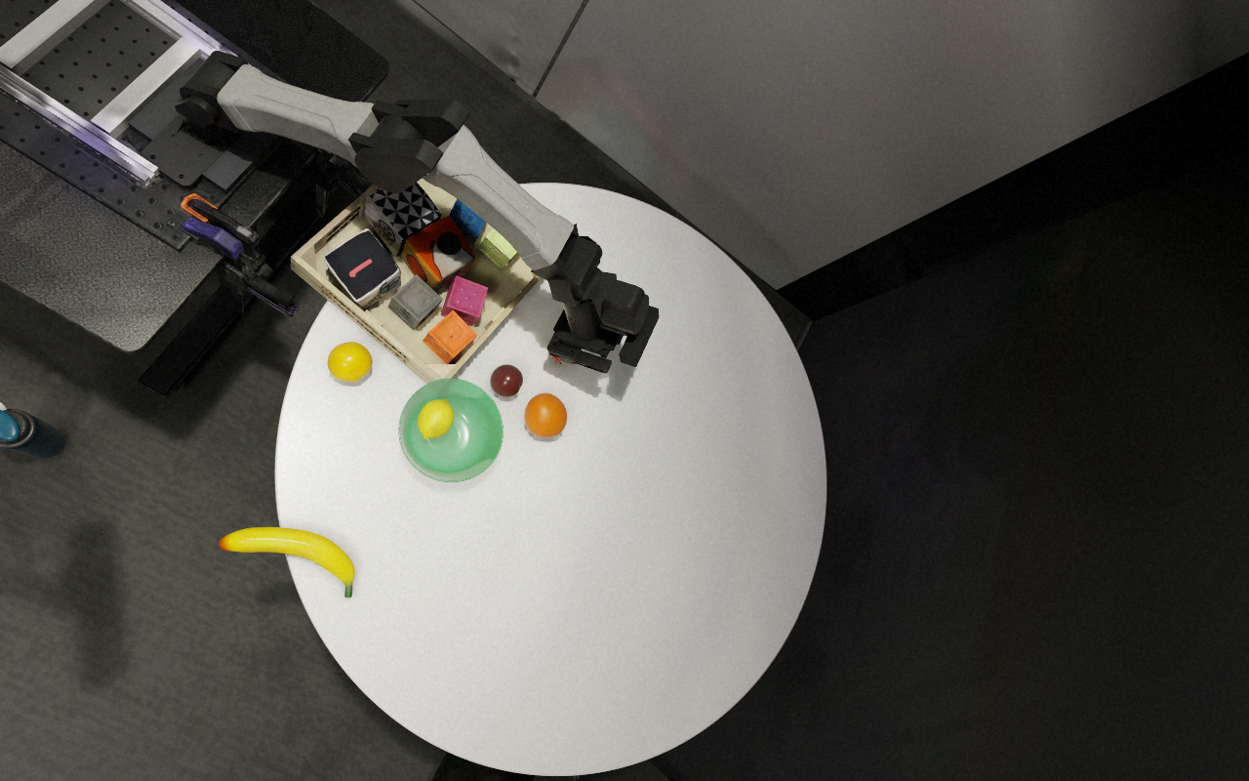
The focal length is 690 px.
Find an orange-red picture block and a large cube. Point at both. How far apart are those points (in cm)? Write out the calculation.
Orange-red picture block: pixel (422, 252), depth: about 103.5 cm
Large cube: pixel (364, 273), depth: about 98.7 cm
Gap across the image: about 8.0 cm
Depth gap = 103.5 - 98.7 = 4.8 cm
Straight-line distance = sqrt(gap across the image^2 + depth gap^2) = sqrt(8.0^2 + 4.8^2) = 9.3 cm
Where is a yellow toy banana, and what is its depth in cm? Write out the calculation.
Pixel: (336, 556)
Opposite edges: (239, 530), (355, 574)
Size in the image = sqrt((355 - 239)^2 + (574 - 530)^2) = 124 px
Real size: about 16.1 cm
Depth = focal length * real size / size in the image = 690 * 16.1 / 124 = 89.6 cm
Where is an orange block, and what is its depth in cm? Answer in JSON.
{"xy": [445, 335], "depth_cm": 105.3}
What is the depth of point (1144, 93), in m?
1.31
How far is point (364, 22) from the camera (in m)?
1.92
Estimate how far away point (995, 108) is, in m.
1.47
